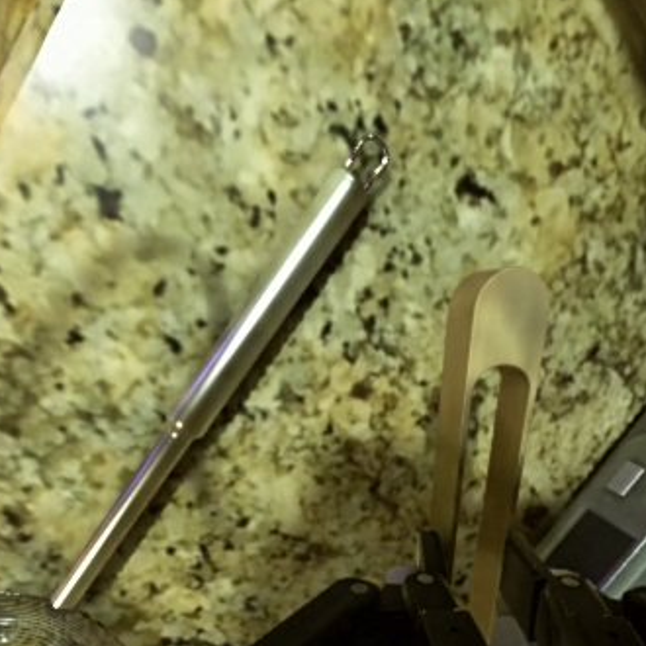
Work out which of the spot at column 412, row 263 and the metal utensil at column 214, row 382 is closer to the camera. Tell me briefly.
Answer:
I'd say the metal utensil at column 214, row 382.
i need the depth for the spot at column 183, row 85
Answer in centimetres. Tell me briefly.
Answer:
About 22.1 centimeters from the camera.
Is the spot at column 502, row 320 more distant from the camera than 8 centimeters?
Answer:
yes
Estimate depth: the spot at column 87, row 500. Answer in centimetres. Tell me briefly.
Answer:
That's 21.2 centimeters.
what depth is the spot at column 492, row 77 at
Answer in centimetres. Tell me briefly.
Answer:
I'd say 24.1 centimeters.
Give me the depth of the spot at column 404, row 631. Answer in centimetres. Tell me briefly.
Answer:
Somewhere near 9.2 centimeters.
Depth of the spot at column 179, row 556 from the viewer, in centimetres? Tell me briefly.
Answer:
Approximately 21.7 centimeters.
